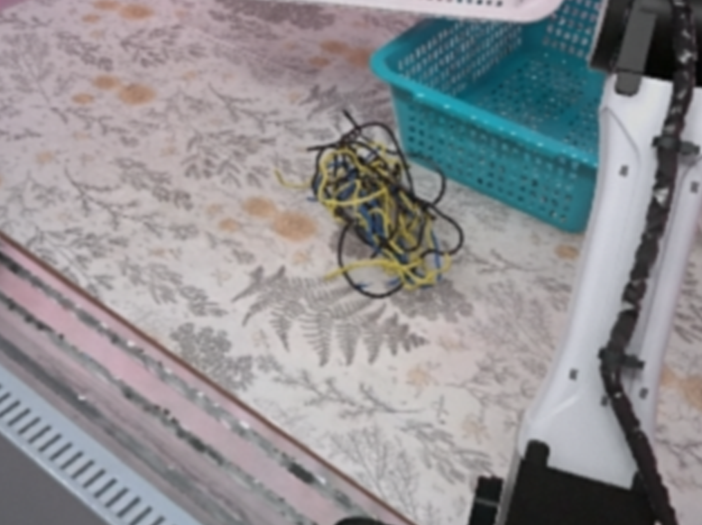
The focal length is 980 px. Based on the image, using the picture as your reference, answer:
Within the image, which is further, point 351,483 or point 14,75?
point 14,75

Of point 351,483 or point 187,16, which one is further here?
point 187,16

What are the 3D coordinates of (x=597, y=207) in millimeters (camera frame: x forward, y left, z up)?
(496, -122, 27)

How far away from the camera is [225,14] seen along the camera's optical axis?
115.3 centimetres

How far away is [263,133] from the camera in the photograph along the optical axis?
973 millimetres

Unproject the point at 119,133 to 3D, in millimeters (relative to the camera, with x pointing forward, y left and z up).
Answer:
(952, 227, 127)

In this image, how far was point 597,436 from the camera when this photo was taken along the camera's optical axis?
48.6cm

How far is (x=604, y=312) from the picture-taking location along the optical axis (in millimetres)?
485

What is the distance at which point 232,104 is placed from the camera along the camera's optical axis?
1.008 m

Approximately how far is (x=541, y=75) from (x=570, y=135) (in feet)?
0.387

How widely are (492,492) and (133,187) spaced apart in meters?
0.501

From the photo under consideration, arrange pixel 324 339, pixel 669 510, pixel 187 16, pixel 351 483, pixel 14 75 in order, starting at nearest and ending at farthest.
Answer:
pixel 669 510, pixel 351 483, pixel 324 339, pixel 14 75, pixel 187 16

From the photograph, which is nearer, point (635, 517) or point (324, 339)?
point (635, 517)

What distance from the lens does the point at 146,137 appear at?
0.950 m

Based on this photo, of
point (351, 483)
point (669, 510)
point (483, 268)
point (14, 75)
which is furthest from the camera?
point (14, 75)

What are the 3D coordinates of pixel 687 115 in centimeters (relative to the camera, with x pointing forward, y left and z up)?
(47.7, -16.0, 7.0)

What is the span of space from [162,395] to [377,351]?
169 millimetres

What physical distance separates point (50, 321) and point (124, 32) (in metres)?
0.467

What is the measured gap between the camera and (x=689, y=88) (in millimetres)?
470

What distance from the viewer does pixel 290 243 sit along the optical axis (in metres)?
0.851

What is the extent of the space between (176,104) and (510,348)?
0.439m

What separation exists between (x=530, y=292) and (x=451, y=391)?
13.7 cm

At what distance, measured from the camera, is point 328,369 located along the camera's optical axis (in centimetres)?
74.6
